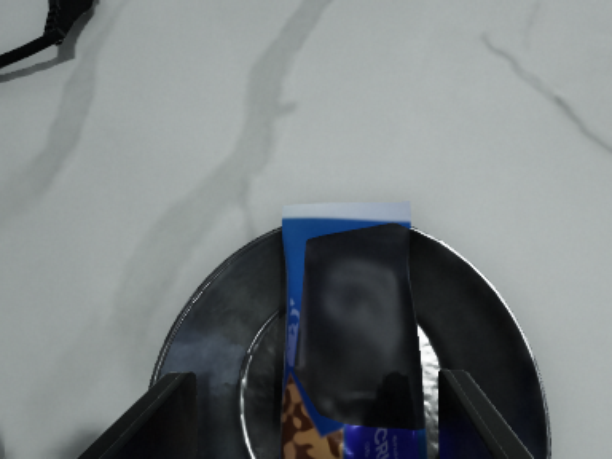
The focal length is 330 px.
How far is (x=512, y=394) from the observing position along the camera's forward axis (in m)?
0.107

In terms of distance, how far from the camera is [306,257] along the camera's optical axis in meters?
0.115

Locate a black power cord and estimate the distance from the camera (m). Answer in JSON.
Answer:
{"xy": [56, 24], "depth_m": 0.194}

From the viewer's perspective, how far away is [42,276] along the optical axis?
164 mm

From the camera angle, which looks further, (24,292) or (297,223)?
(24,292)

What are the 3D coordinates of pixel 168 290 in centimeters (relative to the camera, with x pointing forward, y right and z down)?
(15.5, -6.0, 2.7)

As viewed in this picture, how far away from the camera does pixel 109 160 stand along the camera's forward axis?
0.181 metres

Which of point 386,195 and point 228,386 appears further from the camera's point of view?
point 386,195

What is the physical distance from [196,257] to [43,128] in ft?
0.377

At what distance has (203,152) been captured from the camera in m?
0.177

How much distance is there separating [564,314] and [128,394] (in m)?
0.185

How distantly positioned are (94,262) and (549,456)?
7.55 inches

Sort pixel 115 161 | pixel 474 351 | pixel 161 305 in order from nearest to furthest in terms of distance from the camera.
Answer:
pixel 474 351 < pixel 161 305 < pixel 115 161

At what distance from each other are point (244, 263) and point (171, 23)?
0.550 feet

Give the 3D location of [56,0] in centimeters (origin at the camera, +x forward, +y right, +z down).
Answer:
(19.6, -13.4, -12.4)

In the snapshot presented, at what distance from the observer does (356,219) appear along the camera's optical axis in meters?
0.120

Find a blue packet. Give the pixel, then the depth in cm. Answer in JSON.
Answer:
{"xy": [364, 271], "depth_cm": 11.0}

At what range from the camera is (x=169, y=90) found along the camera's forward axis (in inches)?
7.55

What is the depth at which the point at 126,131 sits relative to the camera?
18.6 centimetres
